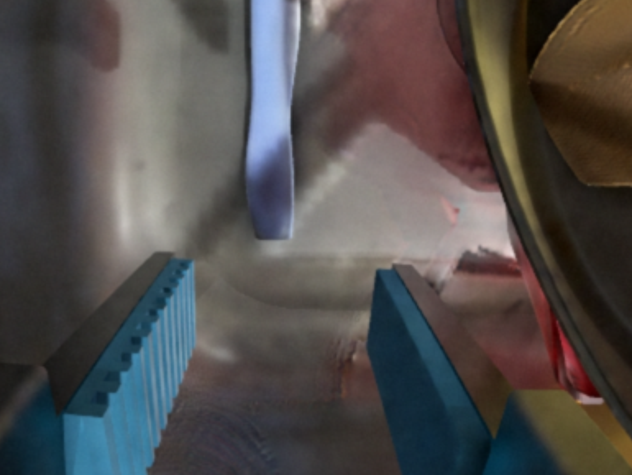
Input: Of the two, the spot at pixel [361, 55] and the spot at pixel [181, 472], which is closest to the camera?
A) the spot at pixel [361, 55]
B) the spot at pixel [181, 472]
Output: B) the spot at pixel [181, 472]
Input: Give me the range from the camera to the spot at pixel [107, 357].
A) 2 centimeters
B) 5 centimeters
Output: B) 5 centimeters
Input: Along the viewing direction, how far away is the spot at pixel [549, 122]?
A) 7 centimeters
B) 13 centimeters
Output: B) 13 centimeters
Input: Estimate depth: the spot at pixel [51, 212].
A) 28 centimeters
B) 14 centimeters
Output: B) 14 centimeters
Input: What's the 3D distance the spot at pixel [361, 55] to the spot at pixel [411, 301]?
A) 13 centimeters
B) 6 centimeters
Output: A) 13 centimeters
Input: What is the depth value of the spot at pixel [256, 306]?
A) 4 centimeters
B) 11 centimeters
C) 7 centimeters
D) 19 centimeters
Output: D) 19 centimeters
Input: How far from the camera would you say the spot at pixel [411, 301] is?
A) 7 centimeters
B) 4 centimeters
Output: A) 7 centimeters
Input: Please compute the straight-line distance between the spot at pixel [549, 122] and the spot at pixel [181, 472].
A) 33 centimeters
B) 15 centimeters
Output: B) 15 centimeters
